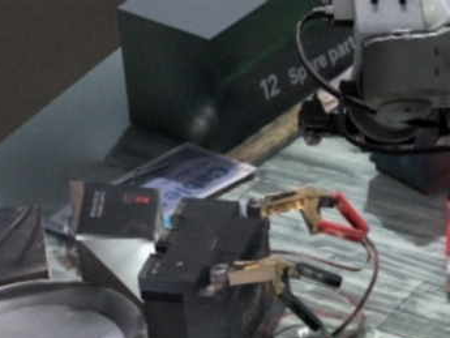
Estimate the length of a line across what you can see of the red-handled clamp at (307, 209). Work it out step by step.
Physical span ≈ 8.0 cm
Opposite edges: (263, 199), (366, 223)
Span in pixels = sqrt((366 - 263)^2 + (223 - 199)^2) = 106 px
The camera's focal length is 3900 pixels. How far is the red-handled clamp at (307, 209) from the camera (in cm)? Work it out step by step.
Depth = focal length * physical span / span in pixels = 3900 * 8.0 / 106 = 294.3 cm
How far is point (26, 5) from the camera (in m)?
3.976
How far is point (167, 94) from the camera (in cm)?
318.9
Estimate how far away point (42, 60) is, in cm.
401.8
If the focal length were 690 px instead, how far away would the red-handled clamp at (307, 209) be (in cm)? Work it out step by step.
Depth = focal length * physical span / span in pixels = 690 * 8.0 / 106 = 52.1 cm
